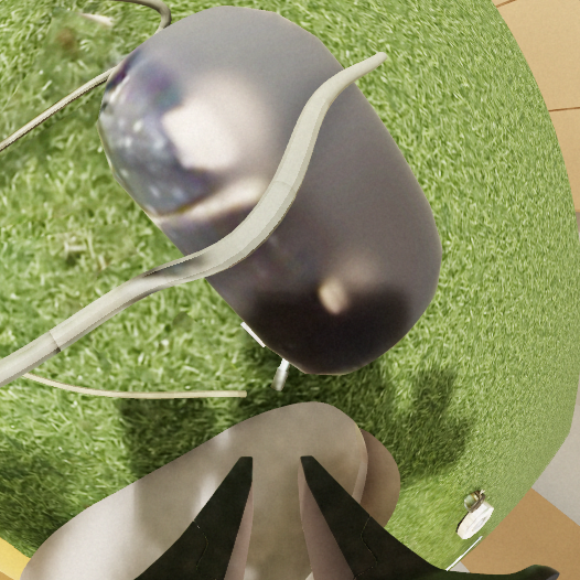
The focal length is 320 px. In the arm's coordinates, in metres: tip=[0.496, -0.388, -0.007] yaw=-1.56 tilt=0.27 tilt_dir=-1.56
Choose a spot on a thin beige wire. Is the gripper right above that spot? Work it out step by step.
Thin beige wire: pixel (226, 394)
Going straight down, the gripper lands at: (236, 386)
Gap right in the picture: about -0.006 m
Gap up in the picture: about -0.001 m
Picture right, in the arm's axes = (cos(yaw), sin(yaw)) = (cos(-1.56), sin(-1.56)) = (0.011, -1.000)
Picture up, in the arm's axes = (-sin(yaw), cos(yaw)) = (1.000, 0.011)
Move = gap right * picture right + gap up * picture up = -0.006 * (0.011, -1.000) + (-0.001) * (1.000, 0.011) = (-0.001, 0.006) m
Goal = tip + move = (0.496, -0.388) + (-0.001, 0.006) = (0.495, -0.382) m
Distance to move = sqrt((-0.001)^2 + 0.006^2) = 0.006 m
Lined up (within 0.02 m)? 0.006 < 0.02, so yes
